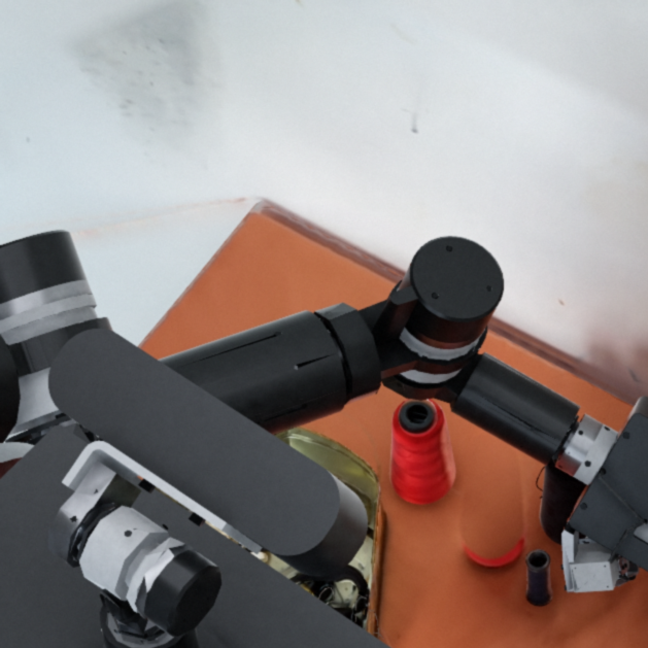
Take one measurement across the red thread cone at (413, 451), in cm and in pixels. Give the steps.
Real size ≈ 5.0 cm
Edge pixels: (390, 451), (452, 451)
Size in the image = 452 − 390 = 62 px
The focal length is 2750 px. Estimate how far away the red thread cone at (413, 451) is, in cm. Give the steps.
Depth = focal length × real size / size in the image = 2750 × 5.0 / 62 = 221.8 cm
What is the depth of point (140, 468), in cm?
121.7
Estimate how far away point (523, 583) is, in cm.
220.1
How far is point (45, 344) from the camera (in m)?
1.839
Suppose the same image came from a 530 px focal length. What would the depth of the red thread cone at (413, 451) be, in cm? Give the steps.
Depth = focal length × real size / size in the image = 530 × 5.0 / 62 = 42.7 cm
